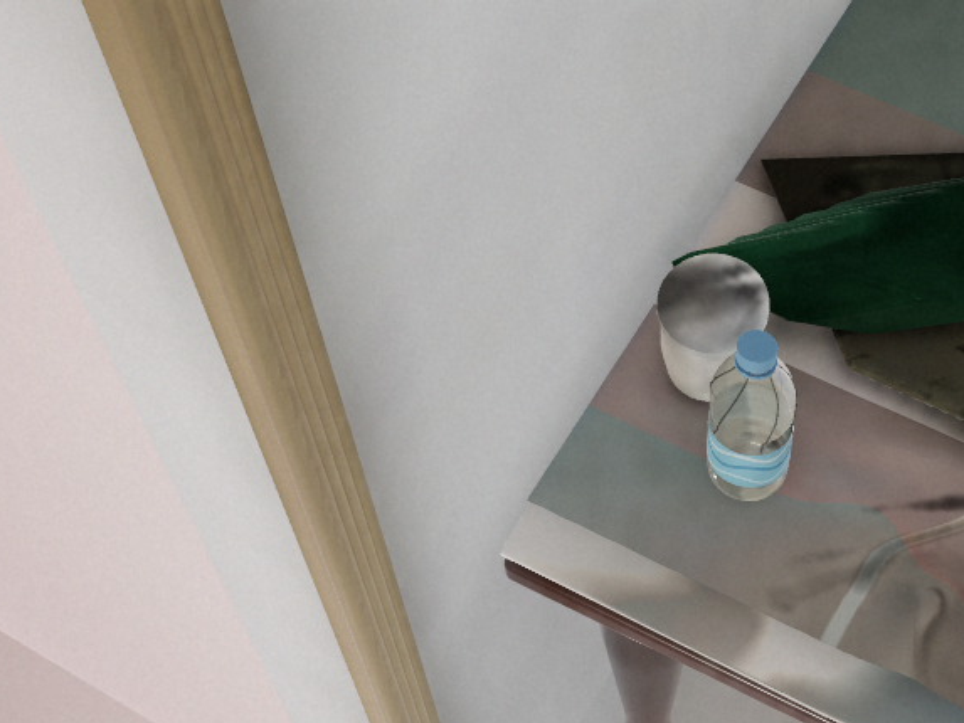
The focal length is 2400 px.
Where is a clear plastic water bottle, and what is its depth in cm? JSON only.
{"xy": [757, 419], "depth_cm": 186.2}
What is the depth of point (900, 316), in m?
2.015
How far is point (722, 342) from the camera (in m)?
1.951
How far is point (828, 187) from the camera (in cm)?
209.8
